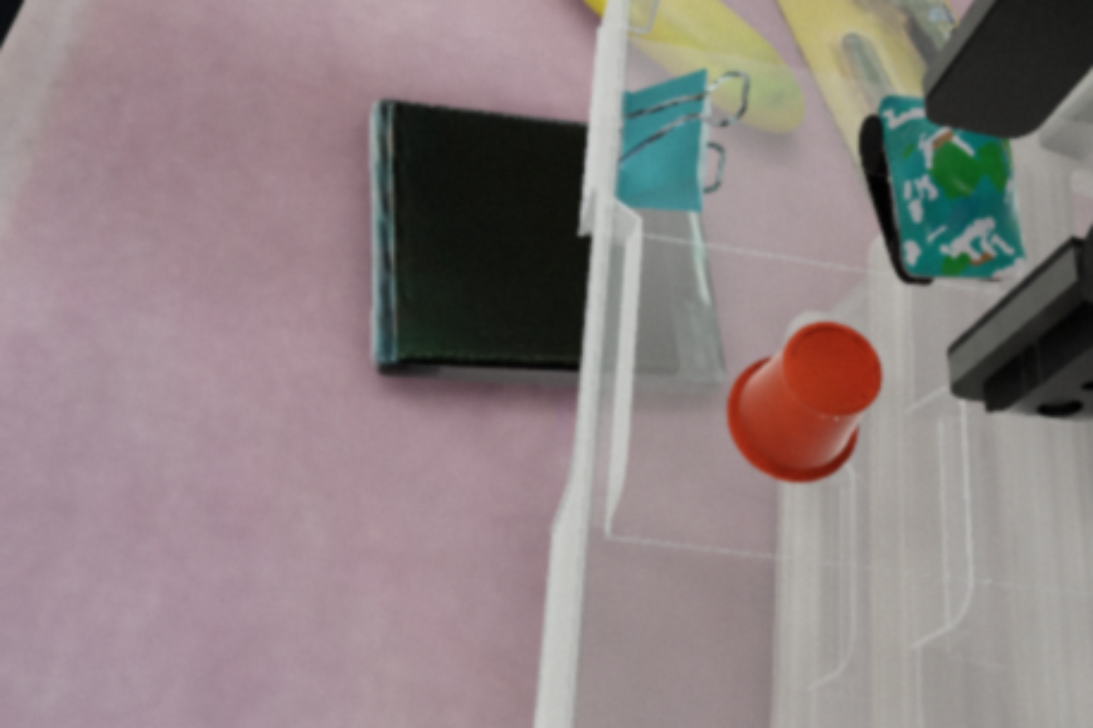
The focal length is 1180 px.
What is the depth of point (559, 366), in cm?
39.1
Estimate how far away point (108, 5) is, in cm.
40.3
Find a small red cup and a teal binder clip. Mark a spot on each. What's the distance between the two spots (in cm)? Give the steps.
Small red cup: at (776, 414), depth ≈ 24.9 cm
Teal binder clip: at (669, 163), depth ≈ 27.6 cm
Gap across the image ≈ 6.3 cm
Depth gap = 27.6 − 24.9 = 2.7 cm
Straight-line distance = √(gap across the image² + depth gap²) = √(6.3² + 2.7²) = 6.9 cm
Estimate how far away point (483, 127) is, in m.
0.42
